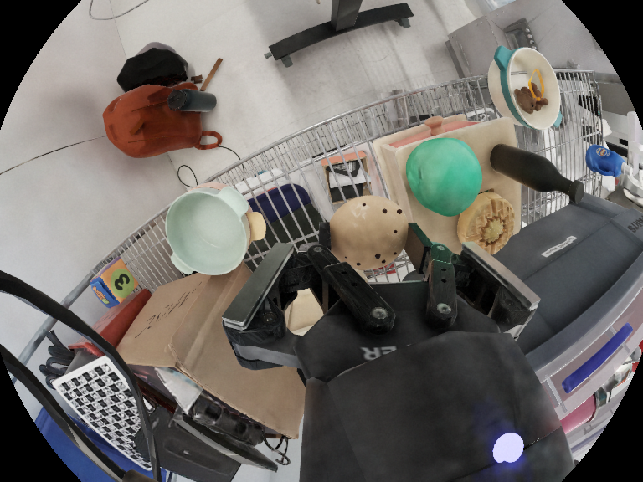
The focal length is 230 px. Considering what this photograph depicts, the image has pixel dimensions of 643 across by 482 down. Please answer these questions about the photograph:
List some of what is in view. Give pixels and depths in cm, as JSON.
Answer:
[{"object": "sage green bowl", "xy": [221, 245], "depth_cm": 33.1}, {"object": "black toy bottle", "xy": [506, 158], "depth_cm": 16.2}, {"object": "rucksack", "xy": [153, 122], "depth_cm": 59.1}, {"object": "number cube toy", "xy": [113, 280], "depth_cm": 34.7}]

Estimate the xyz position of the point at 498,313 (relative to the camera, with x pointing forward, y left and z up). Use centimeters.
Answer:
(8.1, -7.9, -3.2)

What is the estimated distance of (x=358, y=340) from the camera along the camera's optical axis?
0.074 m

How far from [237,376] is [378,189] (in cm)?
66.3

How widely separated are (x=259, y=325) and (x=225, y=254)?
0.275 metres

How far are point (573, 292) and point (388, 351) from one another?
11.60 inches

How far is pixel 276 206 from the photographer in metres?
0.712

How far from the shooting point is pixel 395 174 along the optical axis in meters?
0.262

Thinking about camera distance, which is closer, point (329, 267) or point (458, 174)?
point (329, 267)

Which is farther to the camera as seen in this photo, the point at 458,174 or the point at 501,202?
the point at 501,202

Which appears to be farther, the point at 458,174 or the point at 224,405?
the point at 224,405

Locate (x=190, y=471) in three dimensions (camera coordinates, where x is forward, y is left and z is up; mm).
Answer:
(211, 222, -390)

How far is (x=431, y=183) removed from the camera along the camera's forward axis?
155 mm

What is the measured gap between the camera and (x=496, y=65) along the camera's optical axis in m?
0.197

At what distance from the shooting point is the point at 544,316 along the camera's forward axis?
0.168m

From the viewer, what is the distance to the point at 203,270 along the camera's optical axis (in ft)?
0.981

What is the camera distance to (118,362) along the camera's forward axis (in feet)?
0.199

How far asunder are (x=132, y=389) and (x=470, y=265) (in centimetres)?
18.5
